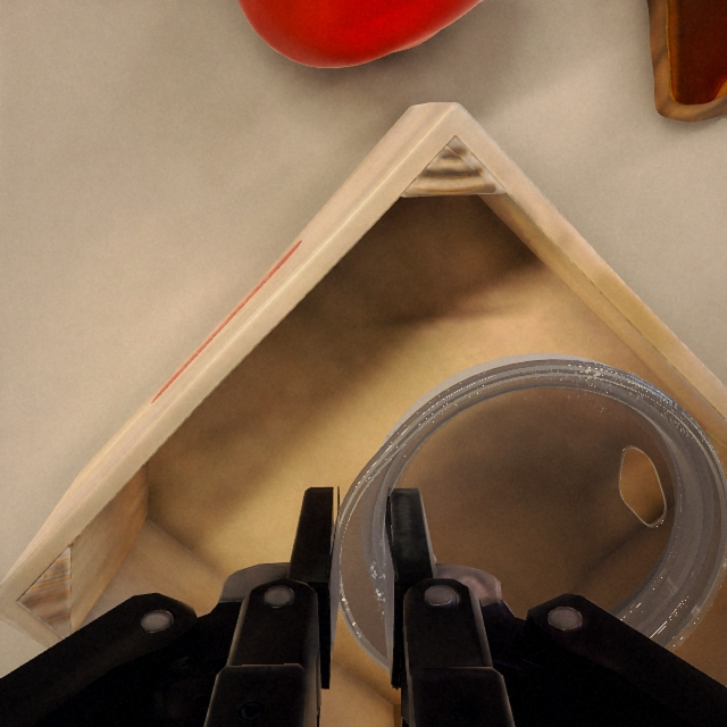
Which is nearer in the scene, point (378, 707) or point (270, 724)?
point (270, 724)

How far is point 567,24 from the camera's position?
19.1 centimetres

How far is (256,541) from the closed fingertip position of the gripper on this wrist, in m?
0.060

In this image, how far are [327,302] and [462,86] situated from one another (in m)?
0.063

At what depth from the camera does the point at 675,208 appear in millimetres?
203

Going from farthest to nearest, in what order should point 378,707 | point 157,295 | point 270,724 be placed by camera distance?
point 378,707, point 157,295, point 270,724

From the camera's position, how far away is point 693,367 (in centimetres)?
14.9

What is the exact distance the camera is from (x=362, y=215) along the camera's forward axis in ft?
0.458

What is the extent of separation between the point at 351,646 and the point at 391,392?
0.260 feet

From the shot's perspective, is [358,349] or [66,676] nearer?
[66,676]

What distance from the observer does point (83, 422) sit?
0.216 metres

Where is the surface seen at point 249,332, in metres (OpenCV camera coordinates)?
(-0.021, -0.006, 0.146)

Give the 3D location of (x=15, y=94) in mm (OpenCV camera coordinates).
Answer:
(-84, -65, 192)

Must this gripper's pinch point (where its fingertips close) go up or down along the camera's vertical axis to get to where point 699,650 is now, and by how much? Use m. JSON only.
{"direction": "down", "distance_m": 0.029}

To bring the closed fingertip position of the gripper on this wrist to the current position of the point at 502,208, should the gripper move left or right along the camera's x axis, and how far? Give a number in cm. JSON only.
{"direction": "right", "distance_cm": 3.1}

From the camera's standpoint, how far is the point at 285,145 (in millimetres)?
197

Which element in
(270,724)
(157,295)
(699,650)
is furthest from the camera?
(157,295)

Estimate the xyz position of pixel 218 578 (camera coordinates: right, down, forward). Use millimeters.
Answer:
(-41, 60, 222)

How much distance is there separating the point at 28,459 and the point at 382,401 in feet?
0.325

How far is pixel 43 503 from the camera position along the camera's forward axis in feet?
0.731

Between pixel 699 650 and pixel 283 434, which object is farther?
pixel 283 434

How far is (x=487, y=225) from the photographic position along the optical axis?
0.199m

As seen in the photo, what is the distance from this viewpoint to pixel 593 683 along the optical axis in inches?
4.39

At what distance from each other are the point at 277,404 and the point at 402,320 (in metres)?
0.040

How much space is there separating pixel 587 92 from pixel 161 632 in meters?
0.157

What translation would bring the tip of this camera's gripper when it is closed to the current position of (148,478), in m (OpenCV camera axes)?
(-0.058, -0.005, 0.045)
